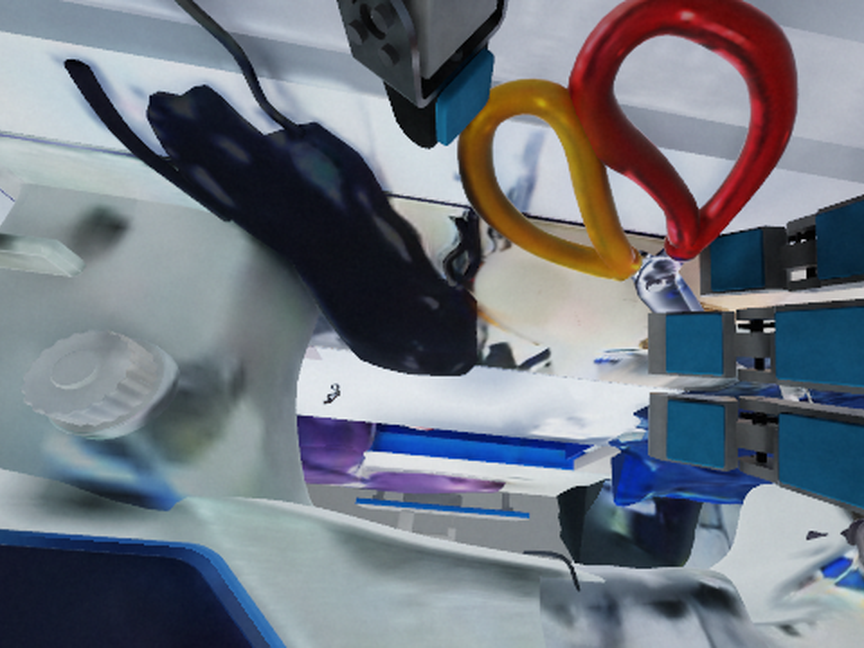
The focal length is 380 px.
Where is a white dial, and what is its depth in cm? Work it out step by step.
Location: (83, 382)
Edge pixels: (85, 437), (115, 333)
Apparent size = √((115 − 85)² + (437 − 333)²) = 108 px
True size ≈ 3.7 cm
Depth = focal length × true size / apparent size = 380 × 3.7 / 108 = 13.0 cm
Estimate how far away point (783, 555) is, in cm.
19.5
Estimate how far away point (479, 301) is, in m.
0.234
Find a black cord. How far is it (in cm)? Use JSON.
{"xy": [220, 36], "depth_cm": 11.2}
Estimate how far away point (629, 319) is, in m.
0.240
